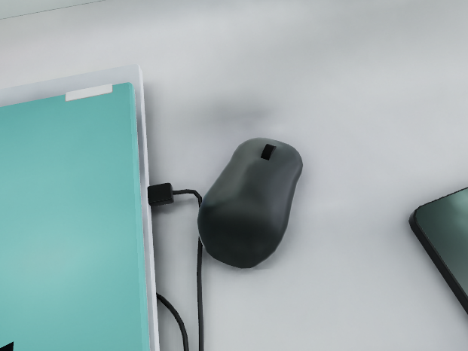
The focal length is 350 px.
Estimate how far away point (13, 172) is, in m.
0.25
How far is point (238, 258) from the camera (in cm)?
21.7
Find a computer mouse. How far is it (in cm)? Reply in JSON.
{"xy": [230, 209], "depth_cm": 21.3}
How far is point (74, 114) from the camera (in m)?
0.26
